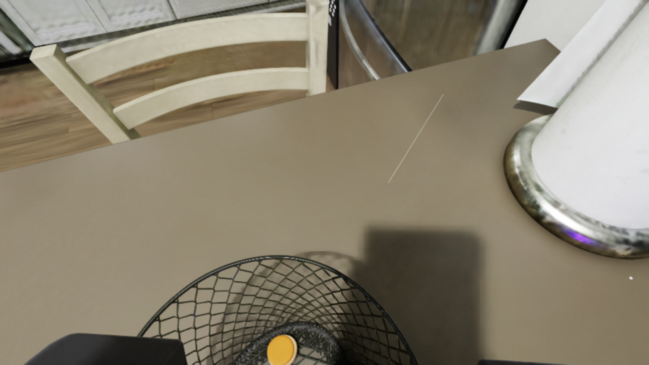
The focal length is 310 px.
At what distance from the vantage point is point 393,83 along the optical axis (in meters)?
0.446

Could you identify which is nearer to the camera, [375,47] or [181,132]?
[181,132]

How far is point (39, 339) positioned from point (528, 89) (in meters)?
0.561

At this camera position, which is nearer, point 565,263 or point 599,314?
point 599,314

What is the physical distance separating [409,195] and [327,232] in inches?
3.97

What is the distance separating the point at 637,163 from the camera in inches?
9.24

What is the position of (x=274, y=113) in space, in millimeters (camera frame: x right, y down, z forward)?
(-69, -94, 422)

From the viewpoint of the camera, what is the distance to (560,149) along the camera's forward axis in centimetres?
28.9

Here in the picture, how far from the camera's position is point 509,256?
0.996ft

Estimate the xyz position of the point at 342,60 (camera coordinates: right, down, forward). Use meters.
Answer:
(0.082, -0.554, 1.407)

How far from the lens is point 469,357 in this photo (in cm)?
25.9

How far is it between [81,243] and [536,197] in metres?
0.475

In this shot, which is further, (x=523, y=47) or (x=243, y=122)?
(x=523, y=47)

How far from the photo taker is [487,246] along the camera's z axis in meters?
0.310

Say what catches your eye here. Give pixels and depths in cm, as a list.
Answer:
- wooden chair (147, 46): 50.9 cm
- yellow-orange disc (279, 351): 25.6 cm
- black wire basket (315, 335): 26.8 cm
- silver paper towel holder (582, 227): 29.3 cm

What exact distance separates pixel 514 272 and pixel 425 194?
0.366ft

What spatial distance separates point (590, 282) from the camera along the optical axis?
0.288 meters

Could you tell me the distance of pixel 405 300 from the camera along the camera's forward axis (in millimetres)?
285
